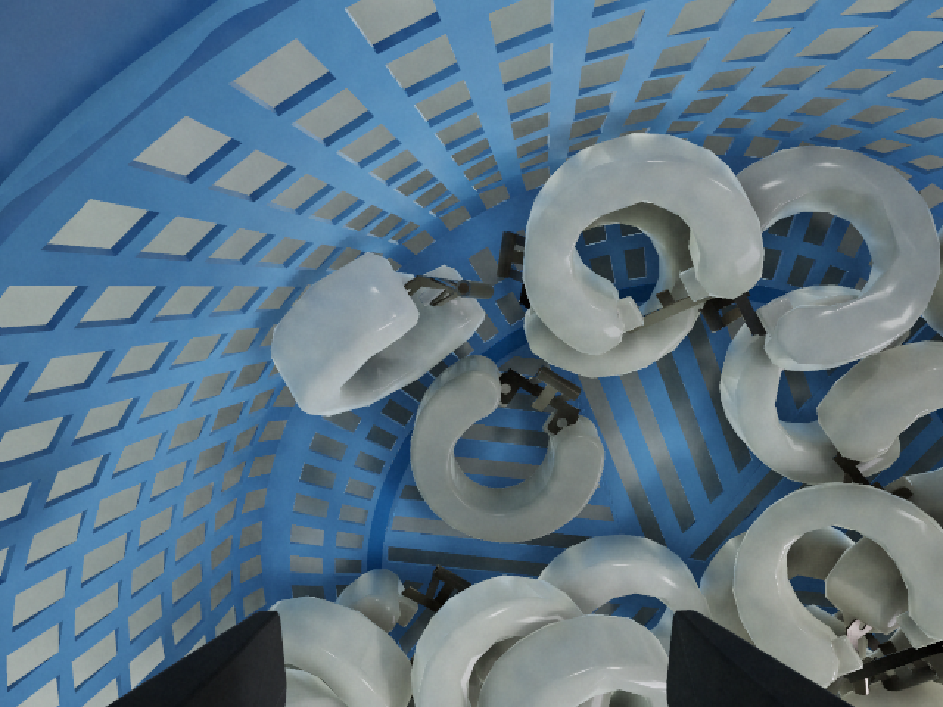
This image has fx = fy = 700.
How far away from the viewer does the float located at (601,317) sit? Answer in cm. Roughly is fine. 13 centimeters
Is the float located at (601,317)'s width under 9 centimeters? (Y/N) Y
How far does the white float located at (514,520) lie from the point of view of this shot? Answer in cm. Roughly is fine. 15 centimeters
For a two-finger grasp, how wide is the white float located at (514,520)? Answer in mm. 41 millimeters
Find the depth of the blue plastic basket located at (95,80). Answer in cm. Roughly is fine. 5 centimeters
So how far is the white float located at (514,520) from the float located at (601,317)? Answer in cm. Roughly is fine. 5 centimeters
